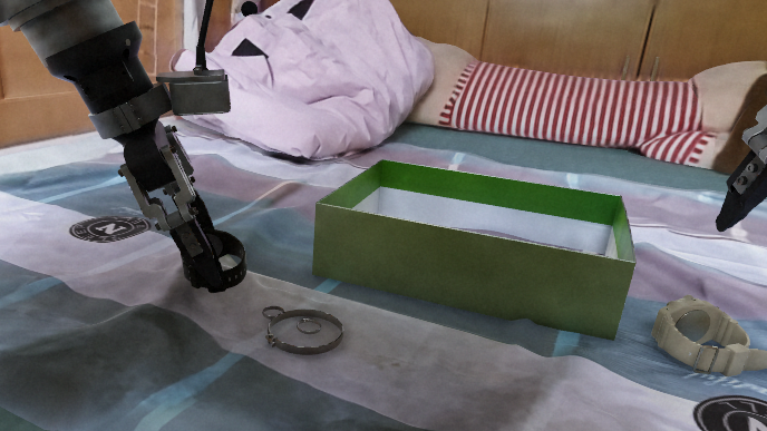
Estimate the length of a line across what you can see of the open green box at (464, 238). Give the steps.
True size ≈ 26.8 cm
Endpoints: (315, 209), (634, 271)
Size in the image = √((634 − 315)² + (271 − 209)²) = 325 px
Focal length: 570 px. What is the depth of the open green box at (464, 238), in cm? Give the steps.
Distance from the camera = focal length × true size / size in the image = 570 × 26.8 / 325 = 47.0 cm
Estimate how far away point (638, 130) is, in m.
1.174
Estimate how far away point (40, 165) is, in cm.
79.8
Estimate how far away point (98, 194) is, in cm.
72.7
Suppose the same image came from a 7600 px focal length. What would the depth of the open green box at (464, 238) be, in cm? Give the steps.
Distance from the camera = focal length × true size / size in the image = 7600 × 26.8 / 325 = 626.7 cm
